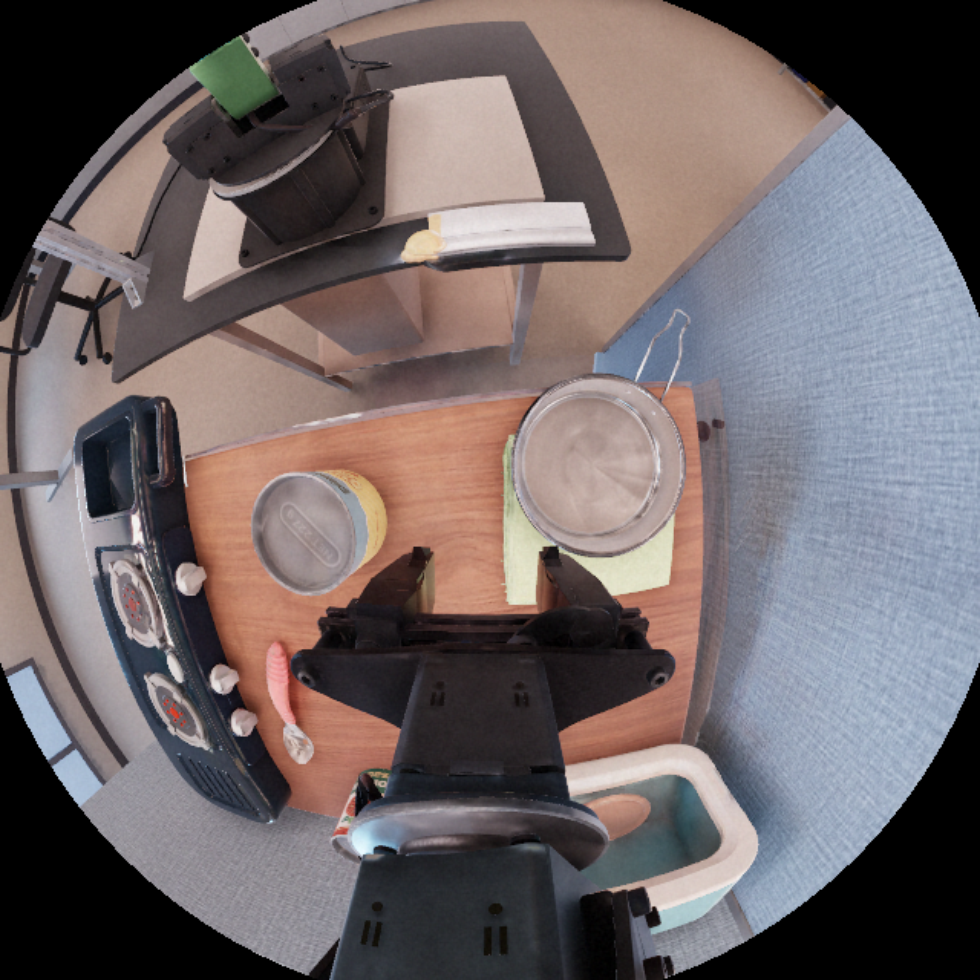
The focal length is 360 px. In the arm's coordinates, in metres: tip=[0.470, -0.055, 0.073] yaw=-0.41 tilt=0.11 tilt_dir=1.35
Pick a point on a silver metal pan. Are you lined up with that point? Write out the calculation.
Silver metal pan: at (581, 450)
Where the gripper would land: (489, 535)
Error right in the image ≈ 0.055 m
Error up in the image ≈ 0.052 m
Image right, in the arm's axes = (cos(yaw), sin(yaw)) = (cos(-0.41), sin(-0.41)) = (0.917, -0.399)
Image up, in the arm's axes = (-sin(yaw), cos(yaw)) = (0.399, 0.917)
Move = error right × image right + error up × image up = 0.055 × (0.917, -0.399) + 0.052 × (0.399, 0.917) = (0.071, 0.026) m
Target = tip + move = (0.470, -0.055) + (0.071, 0.026) = (0.541, -0.029) m
Length of the move = √(0.071² + 0.026²) = 0.076 m
Lined up (within 0.02 m)? 0.076 ≥ 0.02, so no
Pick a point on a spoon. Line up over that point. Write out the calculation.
Spoon: at (277, 660)
Where the gripper would land: (489, 535)
Error right in the image ≈ -0.163 m
Error up in the image ≈ -0.102 m
Image right, in the arm's axes = (cos(yaw), sin(yaw)) = (cos(-0.41), sin(-0.41)) = (0.917, -0.399)
Image up, in the arm's axes = (-sin(yaw), cos(yaw)) = (0.399, 0.917)
Move = error right × image right + error up × image up = -0.163 × (0.917, -0.399) + (-0.102) × (0.399, 0.917) = (-0.190, -0.028) m
Target = tip + move = (0.470, -0.055) + (-0.190, -0.028) = (0.280, -0.083) m
Length of the move = √((-0.190)² + (-0.028)²) = 0.192 m
Lined up already (within 0.02 m)? 0.192 ≥ 0.02, so no
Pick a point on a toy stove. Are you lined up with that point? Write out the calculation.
Toy stove: at (182, 642)
Where the gripper would land: (489, 535)
Error right in the image ≈ -0.243 m
Error up in the image ≈ -0.089 m
Image right, in the arm's axes = (cos(yaw), sin(yaw)) = (cos(-0.41), sin(-0.41)) = (0.917, -0.399)
Image up, in the arm's axes = (-sin(yaw), cos(yaw)) = (0.399, 0.917)
Move = error right × image right + error up × image up = -0.243 × (0.917, -0.399) + (-0.089) × (0.399, 0.917) = (-0.258, 0.015) m
Target = tip + move = (0.470, -0.055) + (-0.258, 0.015) = (0.212, -0.040) m
Length of the move = √((-0.258)² + 0.015²) = 0.258 m
Lined up (within 0.02 m)? 0.258 ≥ 0.02, so no
